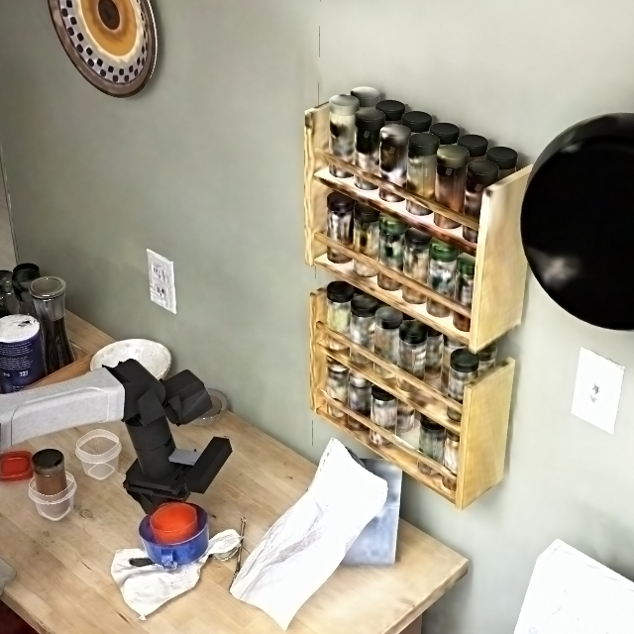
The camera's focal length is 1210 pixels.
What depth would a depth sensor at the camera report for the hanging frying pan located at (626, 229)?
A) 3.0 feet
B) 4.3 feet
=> B) 4.3 feet
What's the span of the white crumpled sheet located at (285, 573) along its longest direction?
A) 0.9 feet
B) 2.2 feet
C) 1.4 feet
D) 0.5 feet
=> A) 0.9 feet
